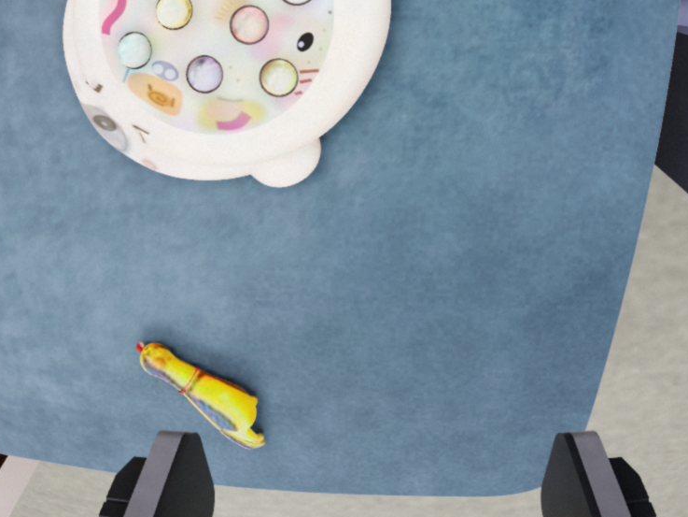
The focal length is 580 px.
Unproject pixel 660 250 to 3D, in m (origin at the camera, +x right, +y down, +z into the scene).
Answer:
(0.717, -0.025, 1.171)

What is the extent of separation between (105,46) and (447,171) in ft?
0.79

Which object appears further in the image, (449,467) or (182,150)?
(449,467)

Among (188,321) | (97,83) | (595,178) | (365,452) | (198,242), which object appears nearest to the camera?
(97,83)

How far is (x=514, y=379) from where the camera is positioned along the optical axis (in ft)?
1.54

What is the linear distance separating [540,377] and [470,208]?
6.78 inches

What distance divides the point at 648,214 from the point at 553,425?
83.5 cm

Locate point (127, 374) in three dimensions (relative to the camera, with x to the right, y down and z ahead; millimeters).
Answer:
(-202, 105, 502)

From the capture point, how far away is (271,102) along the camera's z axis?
0.33m

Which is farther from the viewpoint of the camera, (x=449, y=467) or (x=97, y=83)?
(x=449, y=467)

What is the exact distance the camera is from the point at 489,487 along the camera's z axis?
539mm

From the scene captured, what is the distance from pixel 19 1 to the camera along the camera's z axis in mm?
348

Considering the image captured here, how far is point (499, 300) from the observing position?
1.426 ft

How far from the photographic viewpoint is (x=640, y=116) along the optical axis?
356mm

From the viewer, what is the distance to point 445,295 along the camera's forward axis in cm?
43.6

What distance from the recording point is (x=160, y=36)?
1.024 feet

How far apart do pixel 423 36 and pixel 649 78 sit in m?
0.16
